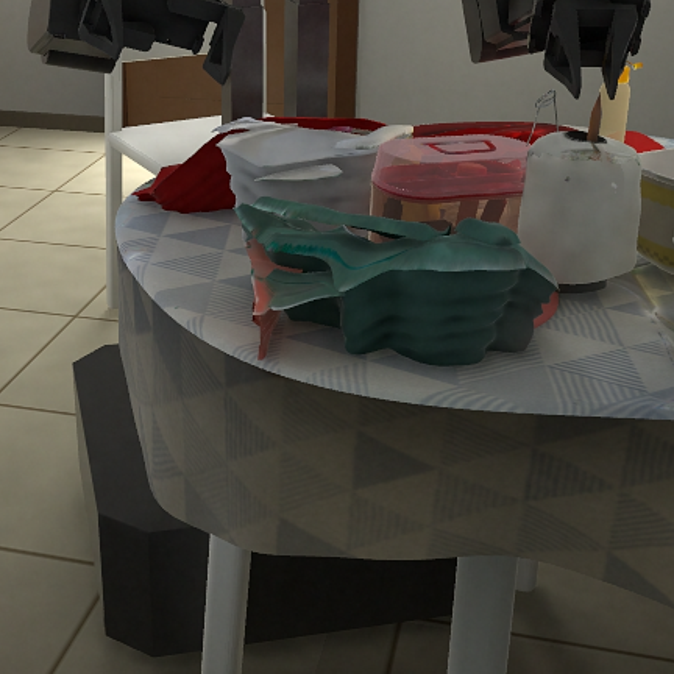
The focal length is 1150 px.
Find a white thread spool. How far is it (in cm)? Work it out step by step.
Position in the image: (593, 181)
Opposite edges: (519, 207), (639, 218)
Size in the image = √((639 − 519)² + (218 − 207)²) = 121 px
Physical size ≈ 10.1 cm
Depth = focal length × physical size / size in the image = 1150 × 10.1 / 121 = 96.0 cm
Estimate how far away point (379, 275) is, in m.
0.888
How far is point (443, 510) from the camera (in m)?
0.891
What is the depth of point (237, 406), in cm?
95.6
